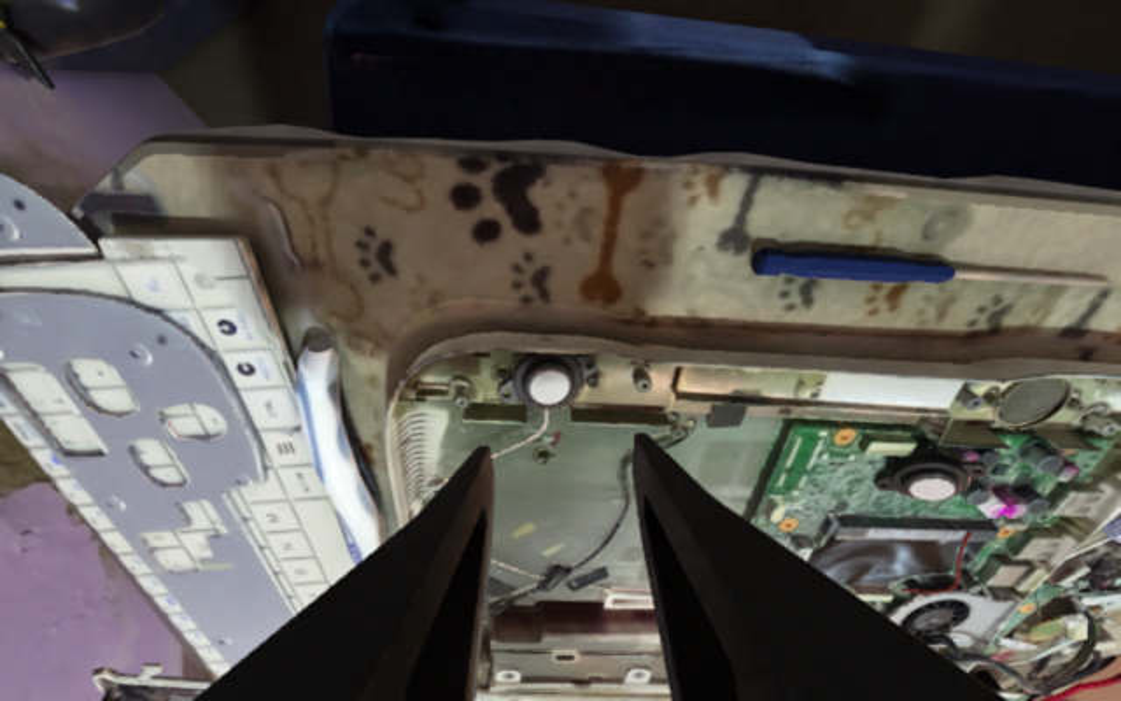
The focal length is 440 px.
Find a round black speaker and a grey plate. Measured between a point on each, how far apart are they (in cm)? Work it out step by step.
Round black speaker: at (922, 484), depth ≈ 15.3 cm
Grey plate: at (160, 365), depth ≈ 13.3 cm
Gap across the image ≈ 25.0 cm
Depth gap = 15.3 - 13.3 = 2.0 cm
Straight-line distance = √(gap across the image² + depth gap²) = √(25.0² + 2.0²) = 25.1 cm
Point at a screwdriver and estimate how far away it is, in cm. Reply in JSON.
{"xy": [827, 261], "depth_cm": 12.6}
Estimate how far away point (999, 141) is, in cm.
18.5
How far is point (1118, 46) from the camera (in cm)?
71.9
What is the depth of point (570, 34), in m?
0.164
